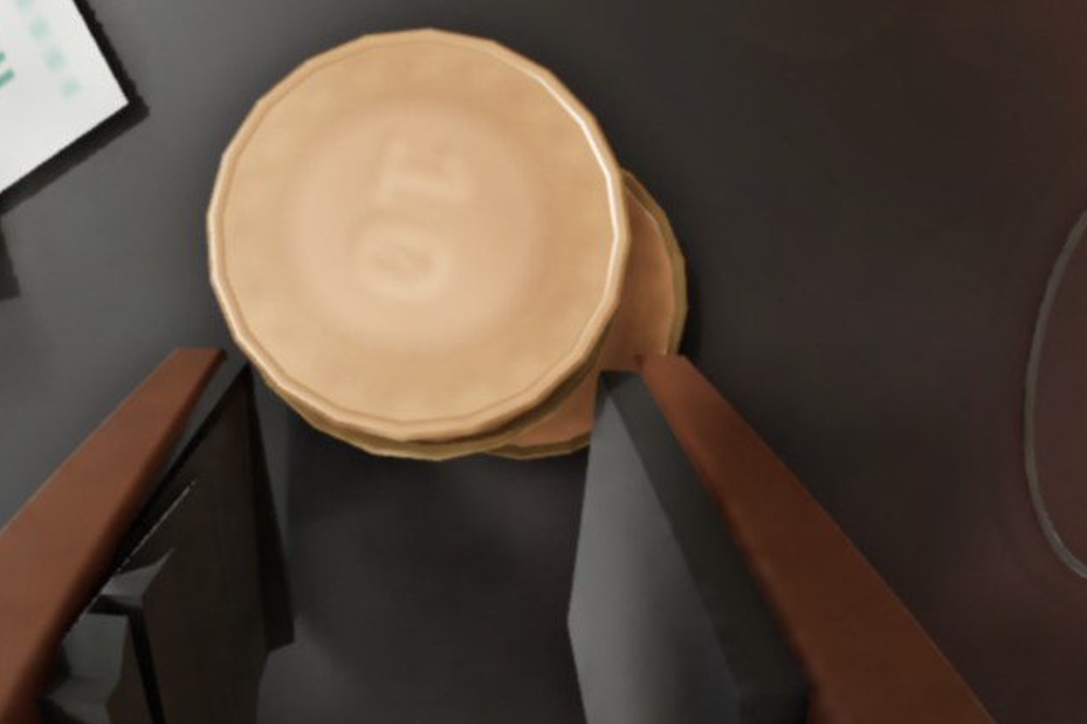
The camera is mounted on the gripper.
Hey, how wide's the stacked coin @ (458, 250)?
My estimate is 2.6 cm.
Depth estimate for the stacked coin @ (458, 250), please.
Maybe 4.8 cm.
